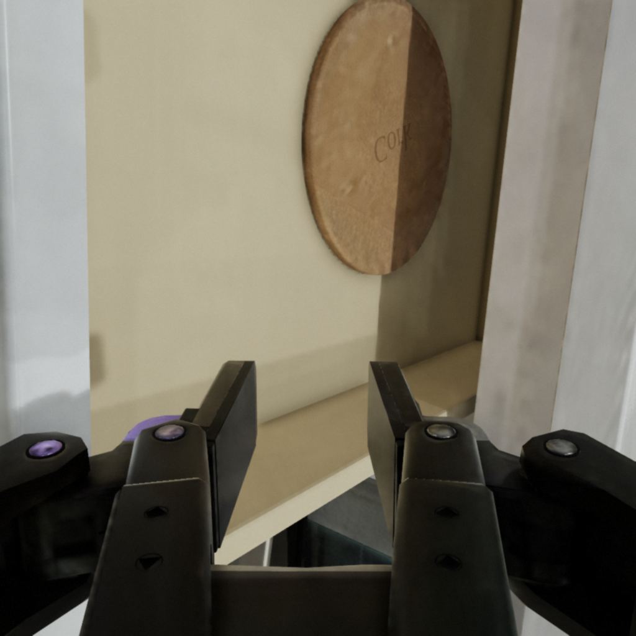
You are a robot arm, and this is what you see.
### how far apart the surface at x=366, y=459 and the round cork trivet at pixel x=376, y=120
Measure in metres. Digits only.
0.22

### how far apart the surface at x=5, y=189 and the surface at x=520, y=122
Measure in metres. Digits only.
0.33

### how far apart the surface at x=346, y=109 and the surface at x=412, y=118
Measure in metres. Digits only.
0.08

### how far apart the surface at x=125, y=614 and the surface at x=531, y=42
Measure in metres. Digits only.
0.39

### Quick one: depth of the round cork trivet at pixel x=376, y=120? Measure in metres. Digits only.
0.40

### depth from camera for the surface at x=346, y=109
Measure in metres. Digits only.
0.37

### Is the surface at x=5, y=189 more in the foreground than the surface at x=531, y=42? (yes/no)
Yes.

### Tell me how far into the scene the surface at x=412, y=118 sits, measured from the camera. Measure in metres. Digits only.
0.44

